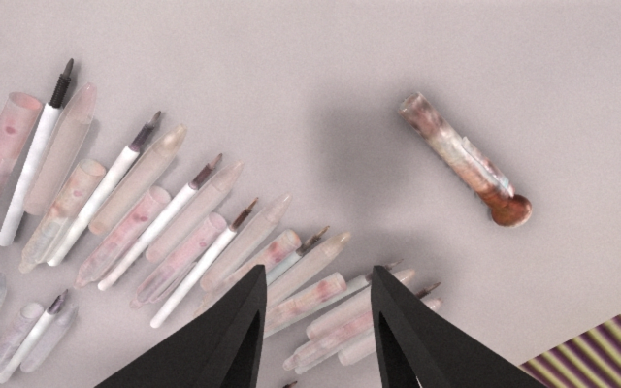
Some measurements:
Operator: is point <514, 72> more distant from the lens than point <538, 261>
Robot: nope
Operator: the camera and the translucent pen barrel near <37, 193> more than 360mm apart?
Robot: nope
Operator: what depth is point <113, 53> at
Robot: approx. 132mm
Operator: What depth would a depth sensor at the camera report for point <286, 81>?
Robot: approx. 136mm
